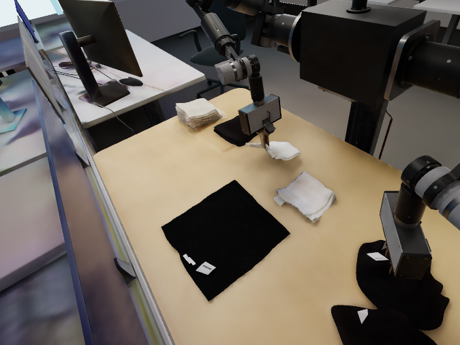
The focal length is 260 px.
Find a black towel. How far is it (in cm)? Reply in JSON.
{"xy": [232, 239], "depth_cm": 81.1}
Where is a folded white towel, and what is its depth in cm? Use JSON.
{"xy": [278, 147], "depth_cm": 101.1}
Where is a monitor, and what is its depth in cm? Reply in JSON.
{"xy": [103, 49], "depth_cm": 146.0}
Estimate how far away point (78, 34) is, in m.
1.576
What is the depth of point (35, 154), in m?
1.313
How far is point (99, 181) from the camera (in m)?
1.033
